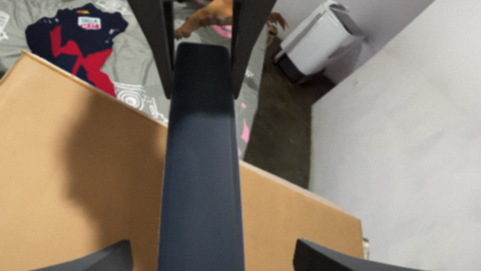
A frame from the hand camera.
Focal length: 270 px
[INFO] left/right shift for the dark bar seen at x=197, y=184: left: 0.7 centimeters
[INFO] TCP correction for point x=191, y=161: left: 1.0 centimeters; up: 3.3 centimeters
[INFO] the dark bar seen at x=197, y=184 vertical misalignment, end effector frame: up: 2.5 centimeters
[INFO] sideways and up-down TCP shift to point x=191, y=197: left: 1.0 centimeters; up: 2.0 centimeters
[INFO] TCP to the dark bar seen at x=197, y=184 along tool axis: 2.0 centimeters
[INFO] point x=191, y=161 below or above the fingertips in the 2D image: above
